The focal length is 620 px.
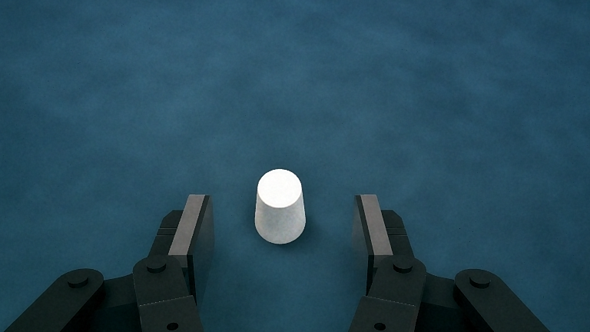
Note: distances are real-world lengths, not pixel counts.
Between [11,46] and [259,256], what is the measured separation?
0.501ft

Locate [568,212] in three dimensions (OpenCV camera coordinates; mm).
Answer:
(107, 18, 243)

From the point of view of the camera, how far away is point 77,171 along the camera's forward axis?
0.249 meters

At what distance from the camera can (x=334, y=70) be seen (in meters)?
0.277

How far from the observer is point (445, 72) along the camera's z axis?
0.277 metres

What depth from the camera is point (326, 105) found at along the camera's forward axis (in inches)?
10.51

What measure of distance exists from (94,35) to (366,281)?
0.183 m

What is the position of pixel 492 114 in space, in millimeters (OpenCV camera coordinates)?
(84, -22, 266)

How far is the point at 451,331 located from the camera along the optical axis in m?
0.155

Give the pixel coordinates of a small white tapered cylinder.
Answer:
[273,211]

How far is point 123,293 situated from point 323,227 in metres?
0.098

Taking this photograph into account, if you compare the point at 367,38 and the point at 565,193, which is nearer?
the point at 565,193

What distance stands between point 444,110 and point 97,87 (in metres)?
0.150

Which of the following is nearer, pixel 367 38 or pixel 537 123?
pixel 537 123

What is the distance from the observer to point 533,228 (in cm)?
23.9

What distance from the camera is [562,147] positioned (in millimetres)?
258

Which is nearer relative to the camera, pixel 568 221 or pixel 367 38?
pixel 568 221

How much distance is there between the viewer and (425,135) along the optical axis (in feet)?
0.853
